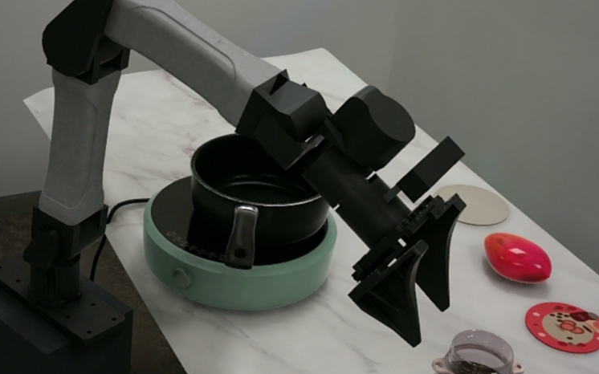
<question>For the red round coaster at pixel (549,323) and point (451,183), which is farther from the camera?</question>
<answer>point (451,183)</answer>
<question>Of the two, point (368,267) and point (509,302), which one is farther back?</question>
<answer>point (509,302)</answer>
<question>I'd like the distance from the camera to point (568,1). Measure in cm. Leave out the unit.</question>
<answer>262</answer>
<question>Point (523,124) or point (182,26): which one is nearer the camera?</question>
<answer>point (182,26)</answer>
